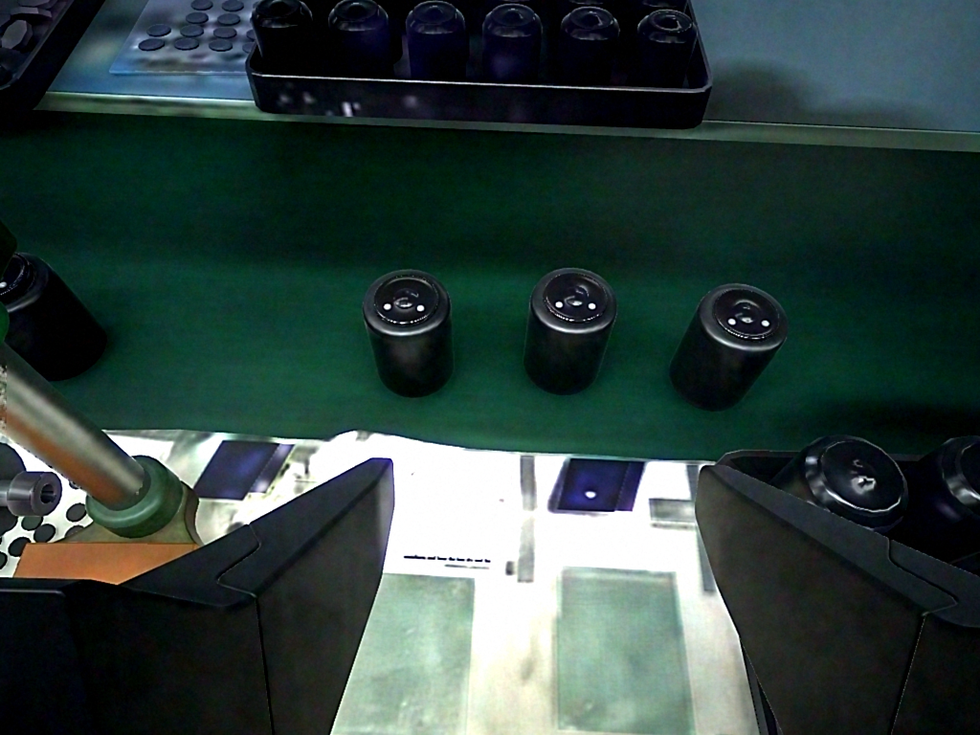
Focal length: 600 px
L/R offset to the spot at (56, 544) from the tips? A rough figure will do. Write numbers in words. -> Twenty-seven centimetres left
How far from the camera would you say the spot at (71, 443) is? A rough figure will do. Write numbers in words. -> Thirty centimetres
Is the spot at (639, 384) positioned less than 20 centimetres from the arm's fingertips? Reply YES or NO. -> NO
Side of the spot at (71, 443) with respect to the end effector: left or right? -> Left
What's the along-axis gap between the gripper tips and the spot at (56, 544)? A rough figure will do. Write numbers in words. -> Twenty centimetres
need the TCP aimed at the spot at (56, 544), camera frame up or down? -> Down
